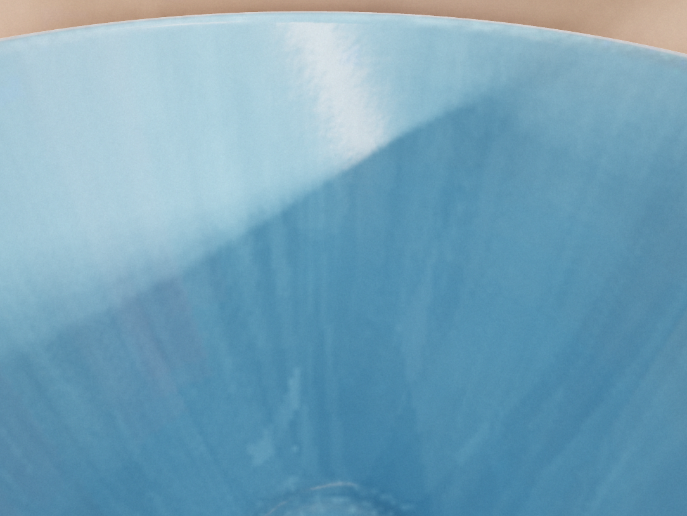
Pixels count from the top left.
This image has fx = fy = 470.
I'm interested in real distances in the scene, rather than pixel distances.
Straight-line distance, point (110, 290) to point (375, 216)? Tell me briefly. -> 4.2 cm
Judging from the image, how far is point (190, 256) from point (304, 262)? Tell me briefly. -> 2.0 cm or so.
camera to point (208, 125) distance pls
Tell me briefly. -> Depth: 6.7 cm.
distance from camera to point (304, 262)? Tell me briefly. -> Point (304, 262) sits about 8.5 cm away.
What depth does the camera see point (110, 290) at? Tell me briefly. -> It's roughly 6.6 cm from the lens.
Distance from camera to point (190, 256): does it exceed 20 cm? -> No
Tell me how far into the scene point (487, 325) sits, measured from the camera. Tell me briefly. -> Close to 7.8 cm.
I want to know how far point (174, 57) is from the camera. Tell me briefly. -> Around 6.0 cm.
